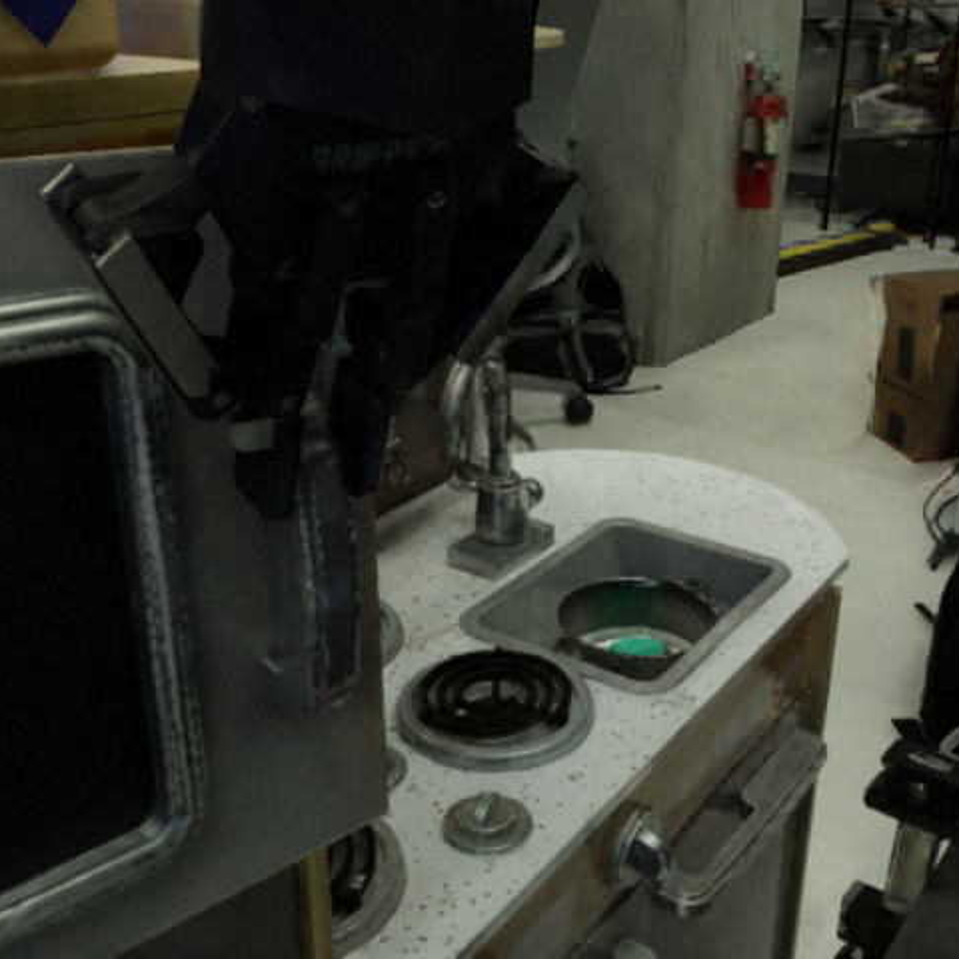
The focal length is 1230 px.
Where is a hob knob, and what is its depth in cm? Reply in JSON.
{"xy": [478, 812], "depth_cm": 70.8}
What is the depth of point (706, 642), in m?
0.922
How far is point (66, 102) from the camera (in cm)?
33.3
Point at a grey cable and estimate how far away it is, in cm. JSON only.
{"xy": [948, 740], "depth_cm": 52.4}
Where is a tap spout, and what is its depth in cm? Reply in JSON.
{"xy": [502, 418], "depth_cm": 100.0}
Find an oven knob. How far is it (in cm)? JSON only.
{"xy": [650, 848], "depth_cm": 76.9}
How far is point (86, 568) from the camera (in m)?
0.334
